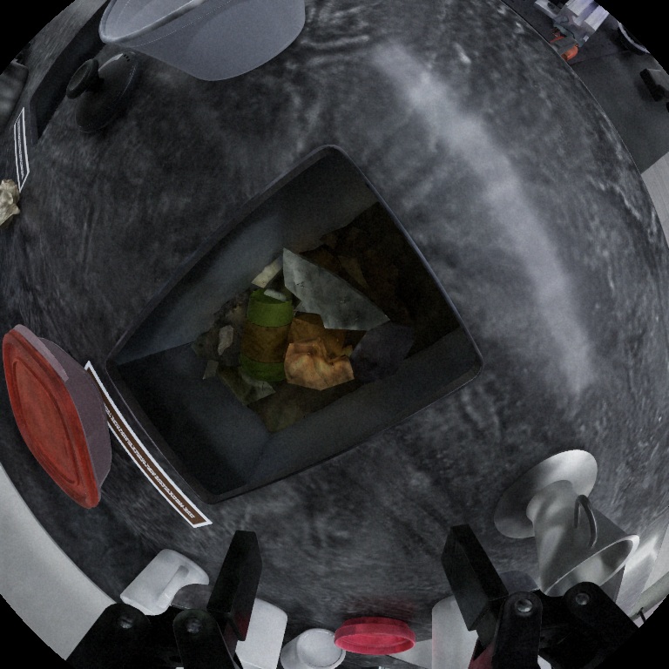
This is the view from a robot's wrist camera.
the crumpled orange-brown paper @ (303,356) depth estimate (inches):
13.7
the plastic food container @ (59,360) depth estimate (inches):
6.6
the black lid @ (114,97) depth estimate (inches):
4.7
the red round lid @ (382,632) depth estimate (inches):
7.4
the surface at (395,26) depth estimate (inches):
4.0
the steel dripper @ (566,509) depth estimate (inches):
4.6
